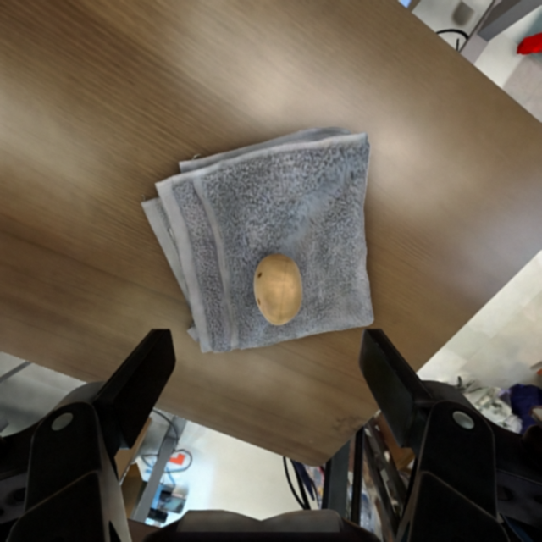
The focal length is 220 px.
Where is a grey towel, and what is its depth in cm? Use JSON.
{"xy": [242, 214], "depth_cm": 16.6}
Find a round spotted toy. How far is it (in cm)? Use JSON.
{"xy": [275, 298], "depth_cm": 14.4}
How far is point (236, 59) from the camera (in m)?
0.159
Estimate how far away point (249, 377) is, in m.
0.263
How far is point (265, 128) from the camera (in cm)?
17.4
